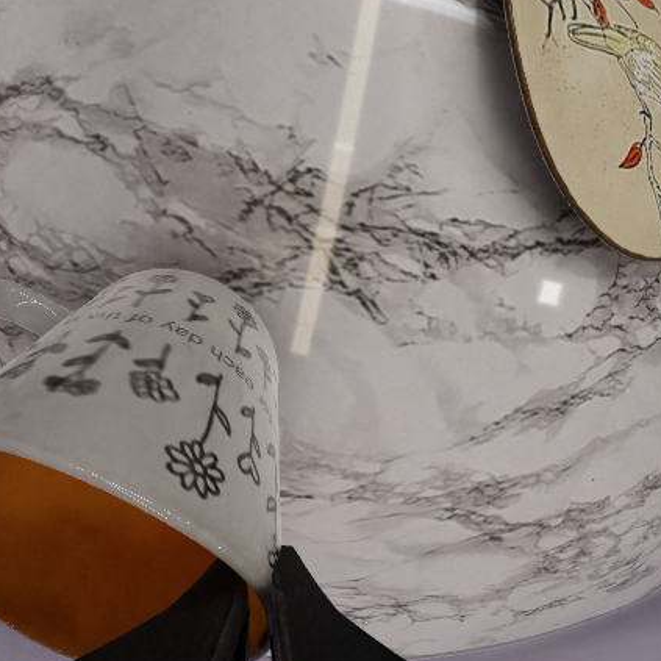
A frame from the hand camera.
Distance (the beige plate at (649, 139), the spot at (608, 217)): 0.061 meters
d(the spot at (643, 96), the white mug at (39, 468)): 0.317 meters
camera depth of the beige plate at (649, 139): 0.154 meters
the white mug at (39, 468) depth value: 0.109 meters
viewer distance to the spot at (83, 649): 0.075 meters
